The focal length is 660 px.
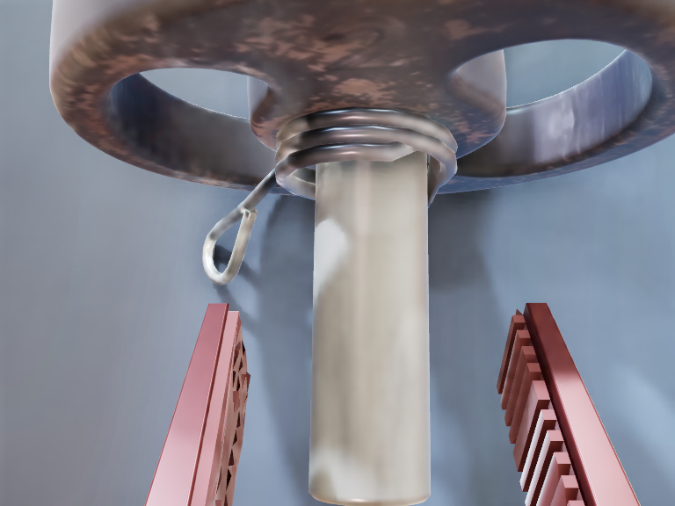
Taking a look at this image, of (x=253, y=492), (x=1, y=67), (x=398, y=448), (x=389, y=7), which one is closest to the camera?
(x=389, y=7)

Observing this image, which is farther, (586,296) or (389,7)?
(586,296)

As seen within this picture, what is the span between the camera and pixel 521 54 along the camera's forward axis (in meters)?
0.246

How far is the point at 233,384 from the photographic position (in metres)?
0.113

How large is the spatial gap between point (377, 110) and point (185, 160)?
7.5 centimetres

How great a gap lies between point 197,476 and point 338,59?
72 mm

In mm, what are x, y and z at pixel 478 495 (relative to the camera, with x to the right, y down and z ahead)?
(47, 80, 218)

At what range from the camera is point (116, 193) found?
0.236 meters

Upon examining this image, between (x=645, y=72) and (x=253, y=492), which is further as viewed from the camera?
(x=253, y=492)

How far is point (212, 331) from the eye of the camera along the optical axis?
4.63 inches

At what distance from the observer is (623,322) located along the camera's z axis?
0.749 feet

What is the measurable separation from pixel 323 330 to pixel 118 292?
11.3 cm

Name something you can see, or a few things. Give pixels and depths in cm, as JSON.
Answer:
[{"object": "spring clip", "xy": [393, 134], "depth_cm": 13.8}, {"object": "steel dumbbell bar", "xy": [381, 278], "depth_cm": 14.1}]

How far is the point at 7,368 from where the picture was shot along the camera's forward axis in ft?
0.738

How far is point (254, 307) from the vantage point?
0.229m

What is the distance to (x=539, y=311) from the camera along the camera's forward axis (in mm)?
122

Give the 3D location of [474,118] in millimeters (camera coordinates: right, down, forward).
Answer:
(31, -30, 148)
